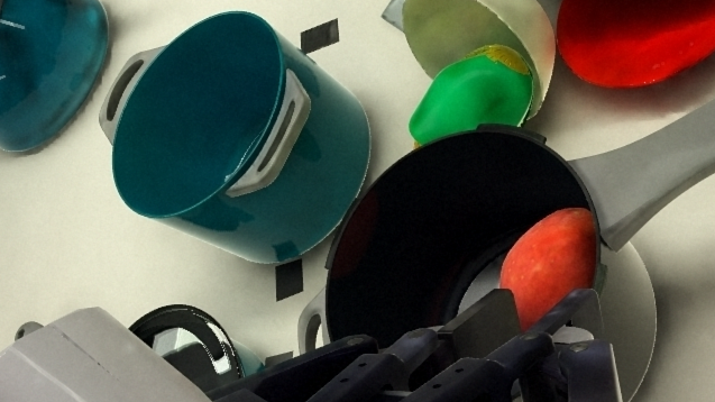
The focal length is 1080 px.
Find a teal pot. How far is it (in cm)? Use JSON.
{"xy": [298, 138], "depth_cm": 51.3}
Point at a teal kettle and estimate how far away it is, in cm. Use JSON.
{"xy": [48, 54], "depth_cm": 71.6}
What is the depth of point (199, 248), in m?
0.610
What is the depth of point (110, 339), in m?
0.150
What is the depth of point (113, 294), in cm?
63.4
